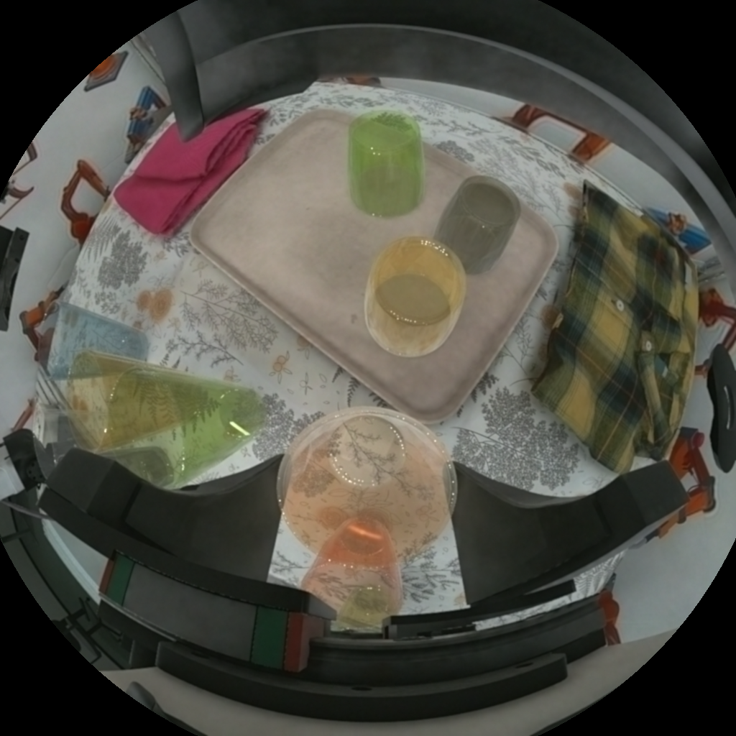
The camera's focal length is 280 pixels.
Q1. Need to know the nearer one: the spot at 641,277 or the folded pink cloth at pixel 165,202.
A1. spot at 641,277

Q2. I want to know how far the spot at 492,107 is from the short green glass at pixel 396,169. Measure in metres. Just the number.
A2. 0.293

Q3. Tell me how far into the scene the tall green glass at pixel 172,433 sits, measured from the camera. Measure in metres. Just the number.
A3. 0.197

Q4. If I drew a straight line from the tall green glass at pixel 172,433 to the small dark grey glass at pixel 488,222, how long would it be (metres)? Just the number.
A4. 0.310

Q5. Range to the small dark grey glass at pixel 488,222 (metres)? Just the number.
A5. 0.177

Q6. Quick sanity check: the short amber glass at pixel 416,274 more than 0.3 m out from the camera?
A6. No

